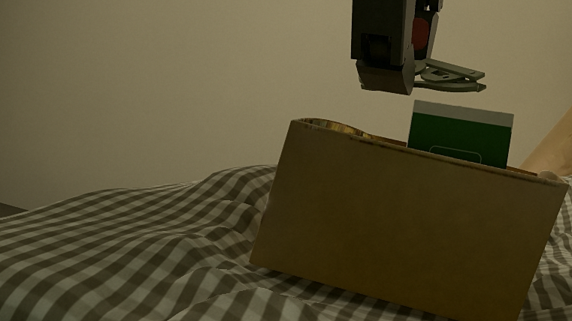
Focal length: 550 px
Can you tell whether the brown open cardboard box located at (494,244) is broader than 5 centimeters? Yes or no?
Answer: Yes.
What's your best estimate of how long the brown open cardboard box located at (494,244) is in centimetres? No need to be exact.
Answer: 18 centimeters.
